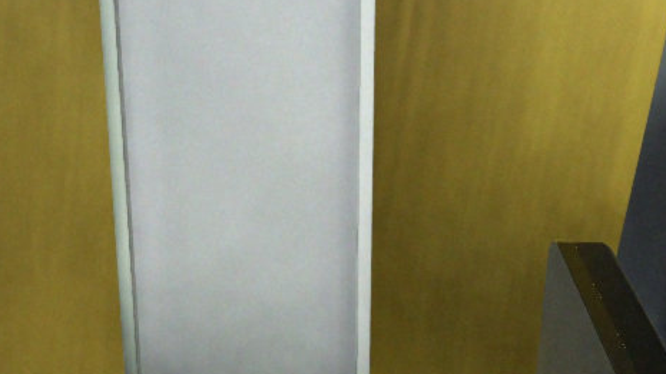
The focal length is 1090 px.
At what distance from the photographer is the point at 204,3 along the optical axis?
140 mm

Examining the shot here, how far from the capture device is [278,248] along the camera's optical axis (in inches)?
5.92

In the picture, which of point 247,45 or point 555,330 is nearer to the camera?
point 555,330

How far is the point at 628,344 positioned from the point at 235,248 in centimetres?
6.6

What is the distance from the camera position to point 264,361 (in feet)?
0.511

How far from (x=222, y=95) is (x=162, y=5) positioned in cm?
1.4

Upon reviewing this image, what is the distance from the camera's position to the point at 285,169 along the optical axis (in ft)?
0.482

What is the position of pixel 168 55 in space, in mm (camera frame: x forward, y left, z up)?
(142, 21, 17)

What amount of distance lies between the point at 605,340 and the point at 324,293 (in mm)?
61

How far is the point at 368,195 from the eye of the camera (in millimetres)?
145

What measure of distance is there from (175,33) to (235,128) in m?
0.015

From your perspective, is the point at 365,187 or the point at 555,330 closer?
the point at 555,330

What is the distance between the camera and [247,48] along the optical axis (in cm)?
14.2

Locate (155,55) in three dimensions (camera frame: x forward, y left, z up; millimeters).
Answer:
(141, 23, 17)

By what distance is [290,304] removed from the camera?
153 millimetres

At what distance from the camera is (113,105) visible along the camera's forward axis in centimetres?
14.0

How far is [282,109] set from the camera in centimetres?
14.4

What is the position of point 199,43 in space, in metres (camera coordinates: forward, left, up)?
(0.141, 0.017, 0.019)

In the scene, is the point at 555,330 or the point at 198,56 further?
the point at 198,56
